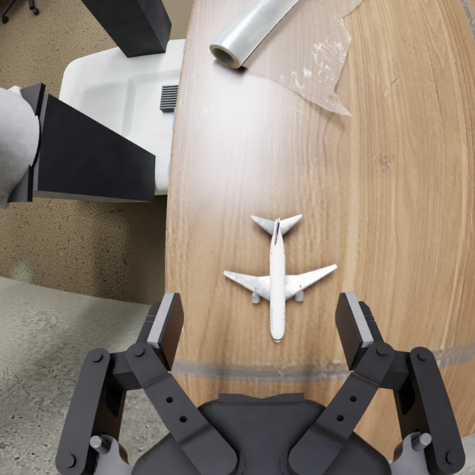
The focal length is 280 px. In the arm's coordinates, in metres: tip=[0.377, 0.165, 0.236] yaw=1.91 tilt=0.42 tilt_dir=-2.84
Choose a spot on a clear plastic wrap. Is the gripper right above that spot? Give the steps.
Clear plastic wrap: at (312, 43)
Going straight down, the gripper lands at: (255, 255)
Gap right in the image ~ 0.073 m
Gap up in the image ~ 0.265 m
Image right, in the arm's axes = (cos(yaw), sin(yaw)) = (cos(1.91), sin(1.91)) = (-0.333, 0.943)
Image up, in the arm's axes = (-sin(yaw), cos(yaw)) = (-0.943, -0.333)
Move = gap right * image right + gap up * image up = 0.073 * (-0.333, 0.943) + 0.265 * (-0.943, -0.333) = (-0.274, -0.019) m
Goal = tip + move = (0.377, 0.165) + (-0.274, -0.019) = (0.103, 0.146) m
Length of the move = sqrt((-0.274)**2 + (-0.019)**2) = 0.275 m
Lined up (within 0.02 m)? 0.275 >= 0.02, so no
